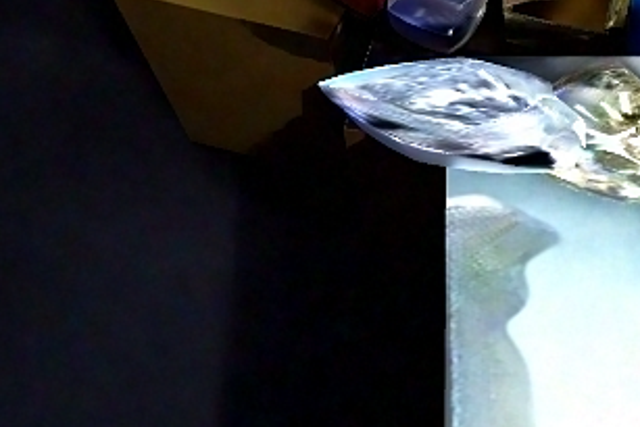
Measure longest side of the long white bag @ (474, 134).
About 1.0 feet
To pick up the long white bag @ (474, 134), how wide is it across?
About 0.4 feet
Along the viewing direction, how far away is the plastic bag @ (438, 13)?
About 5.1 feet
